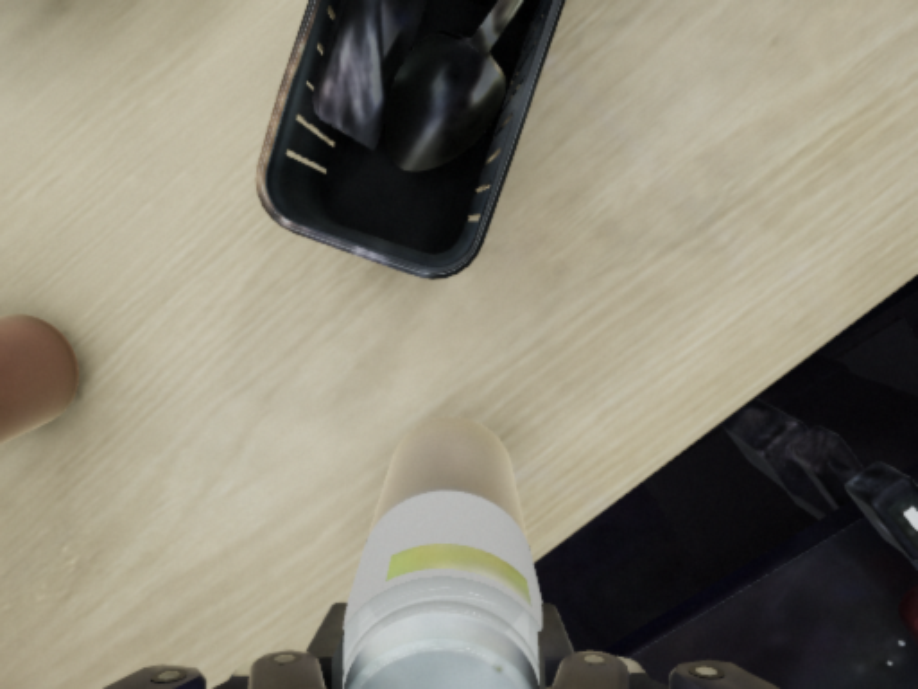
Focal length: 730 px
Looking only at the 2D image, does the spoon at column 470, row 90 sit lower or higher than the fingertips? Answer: higher
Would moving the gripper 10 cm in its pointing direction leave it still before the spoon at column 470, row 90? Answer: nope
